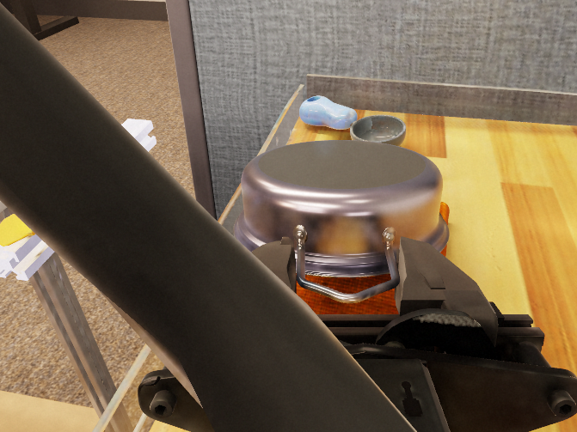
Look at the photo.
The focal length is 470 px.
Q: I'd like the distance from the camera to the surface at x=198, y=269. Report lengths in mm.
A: 26 mm.
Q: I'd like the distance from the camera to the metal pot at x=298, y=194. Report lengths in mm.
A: 172 mm.
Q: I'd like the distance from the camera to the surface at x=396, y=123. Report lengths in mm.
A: 307 mm.
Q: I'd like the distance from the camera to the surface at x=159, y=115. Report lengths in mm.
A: 1617 mm.
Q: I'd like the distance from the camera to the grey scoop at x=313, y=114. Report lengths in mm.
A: 327 mm.
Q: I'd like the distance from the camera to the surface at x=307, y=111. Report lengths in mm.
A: 328 mm.
